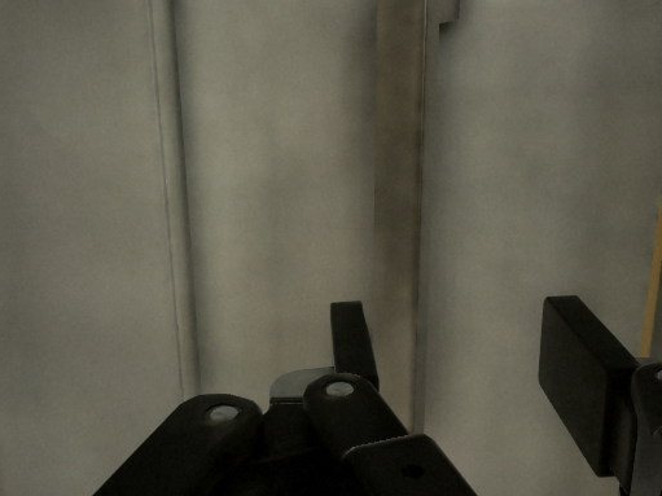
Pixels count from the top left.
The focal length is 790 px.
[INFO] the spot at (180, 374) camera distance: 255 mm
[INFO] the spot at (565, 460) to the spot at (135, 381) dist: 138 mm
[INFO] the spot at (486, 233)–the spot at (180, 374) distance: 109 mm
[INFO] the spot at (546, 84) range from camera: 197 mm
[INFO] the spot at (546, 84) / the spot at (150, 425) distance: 167 mm
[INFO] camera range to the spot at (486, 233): 215 mm
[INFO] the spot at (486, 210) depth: 213 mm
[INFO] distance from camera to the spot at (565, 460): 226 mm
